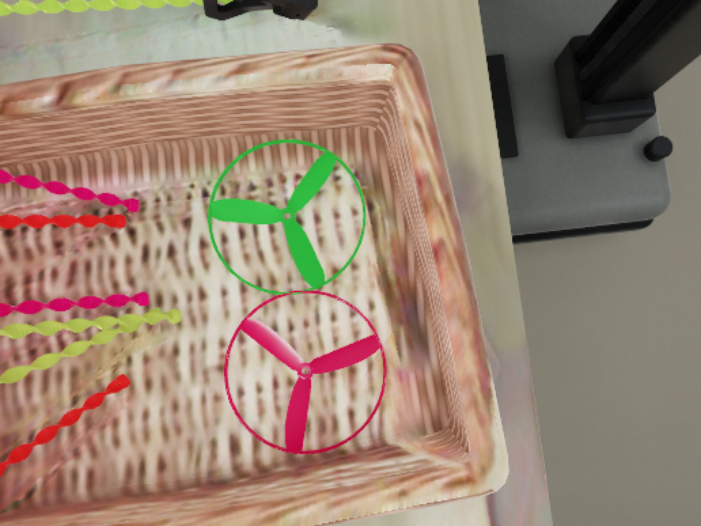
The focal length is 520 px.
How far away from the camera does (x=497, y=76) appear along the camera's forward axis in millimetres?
993

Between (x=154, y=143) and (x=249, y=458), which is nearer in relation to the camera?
(x=249, y=458)

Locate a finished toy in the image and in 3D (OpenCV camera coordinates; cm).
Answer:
(48,328), at (-19.7, 4.3, 34.0)

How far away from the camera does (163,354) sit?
0.41 metres

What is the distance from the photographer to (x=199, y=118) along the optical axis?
398 millimetres

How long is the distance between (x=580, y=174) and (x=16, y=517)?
3.163ft

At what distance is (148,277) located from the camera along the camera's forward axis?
1.378ft

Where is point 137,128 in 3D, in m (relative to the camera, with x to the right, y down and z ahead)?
(-0.161, -0.102, 0.402)

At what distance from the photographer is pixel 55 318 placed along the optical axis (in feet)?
1.36

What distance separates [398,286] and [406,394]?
0.09m

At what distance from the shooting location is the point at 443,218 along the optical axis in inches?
12.93

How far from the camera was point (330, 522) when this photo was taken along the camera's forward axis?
308 millimetres

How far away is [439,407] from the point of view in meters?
0.41

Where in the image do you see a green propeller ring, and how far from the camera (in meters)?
(314, 174), 0.429 meters

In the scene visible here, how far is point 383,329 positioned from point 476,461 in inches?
5.16

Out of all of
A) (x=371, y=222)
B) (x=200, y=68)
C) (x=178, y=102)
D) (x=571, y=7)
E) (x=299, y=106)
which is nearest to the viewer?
(x=200, y=68)

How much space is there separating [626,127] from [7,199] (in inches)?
37.45

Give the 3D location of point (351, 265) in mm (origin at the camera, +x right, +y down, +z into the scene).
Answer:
(1, 2, 420)

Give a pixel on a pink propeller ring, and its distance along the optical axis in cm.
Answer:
[343, 358], 40.7 cm

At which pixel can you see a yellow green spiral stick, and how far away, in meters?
(99,3), 0.398 meters

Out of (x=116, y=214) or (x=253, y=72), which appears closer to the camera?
(x=253, y=72)
